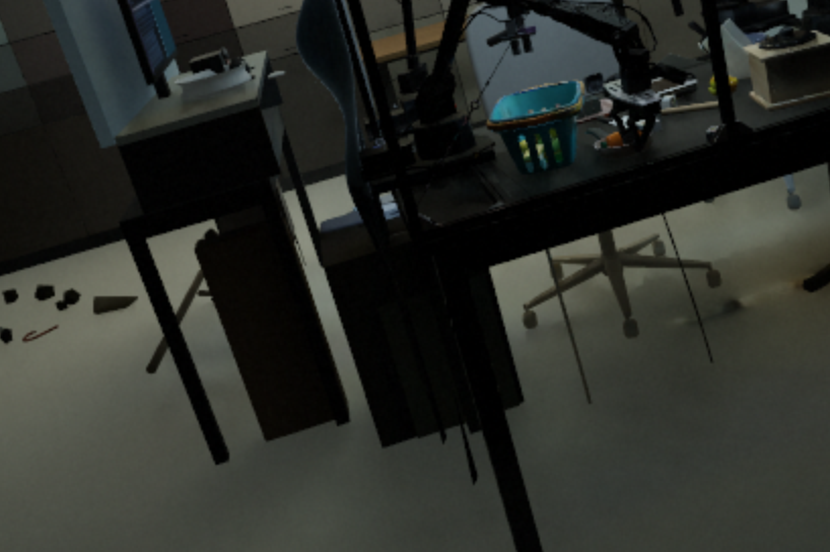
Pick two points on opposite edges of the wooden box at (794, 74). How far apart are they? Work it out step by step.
Physical span: about 11.2 cm
Edge pixels: (789, 49), (801, 103)
Apparent span = sqrt((801 - 789)^2 + (103 - 49)^2) = 55 px
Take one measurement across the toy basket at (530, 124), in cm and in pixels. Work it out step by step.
Physical span: about 17.4 cm
Edge pixels: (487, 127), (575, 127)
Apparent span = 575 - 487 = 88 px
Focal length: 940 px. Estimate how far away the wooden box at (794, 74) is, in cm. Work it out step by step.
Distance from the camera = focal length * physical span / apparent span = 940 * 11.2 / 55 = 191.4 cm
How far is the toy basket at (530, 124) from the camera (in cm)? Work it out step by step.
Distance from the camera = focal length * physical span / apparent span = 940 * 17.4 / 88 = 185.9 cm
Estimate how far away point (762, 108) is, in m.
1.916
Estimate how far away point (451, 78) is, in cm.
201.5
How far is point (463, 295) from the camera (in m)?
1.715
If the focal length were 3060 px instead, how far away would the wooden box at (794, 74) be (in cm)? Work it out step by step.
Distance from the camera = focal length * physical span / apparent span = 3060 * 11.2 / 55 = 623.1 cm
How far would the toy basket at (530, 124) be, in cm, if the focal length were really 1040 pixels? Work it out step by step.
Distance from the camera = focal length * physical span / apparent span = 1040 * 17.4 / 88 = 205.6 cm
